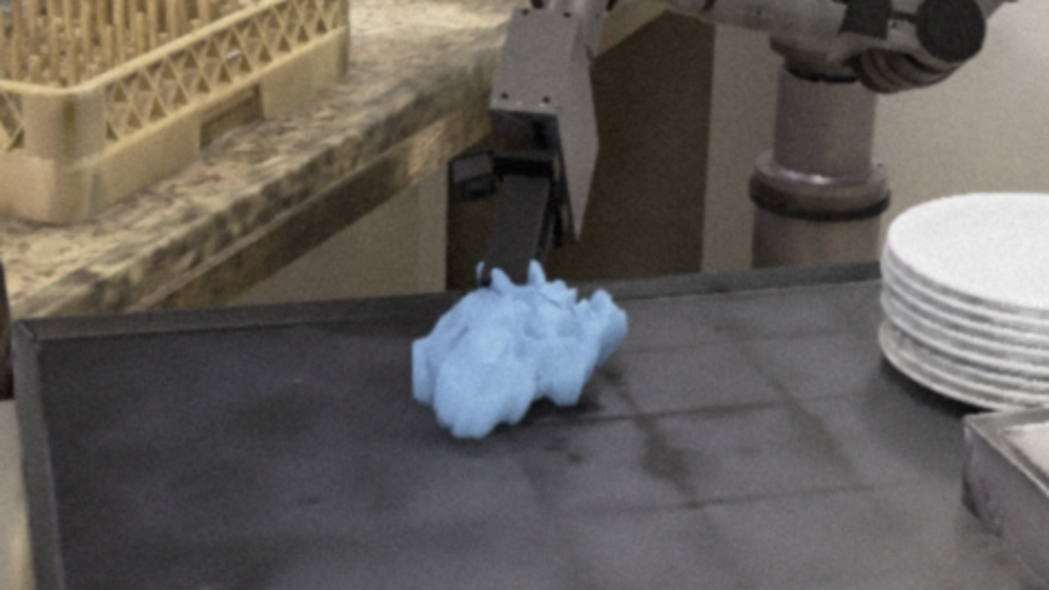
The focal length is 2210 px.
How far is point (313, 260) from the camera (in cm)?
305.9
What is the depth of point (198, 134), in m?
1.86
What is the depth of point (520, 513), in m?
1.21
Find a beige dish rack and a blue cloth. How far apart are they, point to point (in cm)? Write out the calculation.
Beige dish rack: pixel (136, 69), depth ≈ 175.1 cm
Blue cloth: pixel (475, 378), depth ≈ 129.4 cm
Gap across the image ≈ 35.6 cm
Depth gap = 175.1 − 129.4 = 45.7 cm
Distance = √(gap across the image² + depth gap²) = √(35.6² + 45.7²) = 57.9 cm
